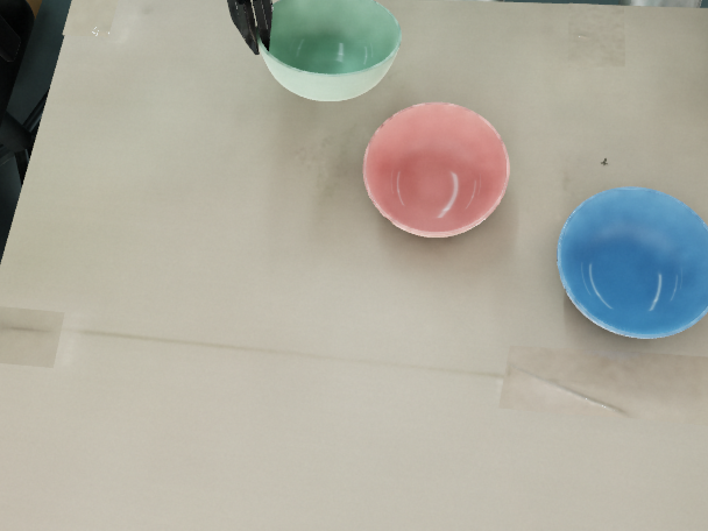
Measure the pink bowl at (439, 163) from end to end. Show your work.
Real size ~ 13.1 cm
Opposite edges: (386, 218), (485, 119)
Apparent size = sqrt((485 - 386)**2 + (218 - 119)**2) = 140 px
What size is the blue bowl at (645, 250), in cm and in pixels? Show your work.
Real size ~ 13.5 cm
Opposite edges: (580, 203), (697, 321)
Apparent size = sqrt((697 - 580)**2 + (321 - 203)**2) = 166 px
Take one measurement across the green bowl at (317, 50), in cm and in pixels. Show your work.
Real size ~ 12.8 cm
Opposite edges: (258, 45), (400, 45)
Apparent size = 400 - 258 = 142 px
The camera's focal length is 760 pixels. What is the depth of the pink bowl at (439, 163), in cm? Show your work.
Depth = focal length * real size / apparent size = 760 * 13.1 / 140 = 71.1 cm
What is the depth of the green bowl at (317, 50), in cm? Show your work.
Depth = focal length * real size / apparent size = 760 * 12.8 / 142 = 68.5 cm
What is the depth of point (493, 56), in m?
0.802
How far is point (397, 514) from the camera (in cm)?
65.2
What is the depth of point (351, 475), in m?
0.668
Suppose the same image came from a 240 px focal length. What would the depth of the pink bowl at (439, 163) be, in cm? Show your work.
Depth = focal length * real size / apparent size = 240 * 13.1 / 140 = 22.5 cm
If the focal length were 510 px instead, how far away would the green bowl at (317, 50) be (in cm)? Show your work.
Depth = focal length * real size / apparent size = 510 * 12.8 / 142 = 46.0 cm
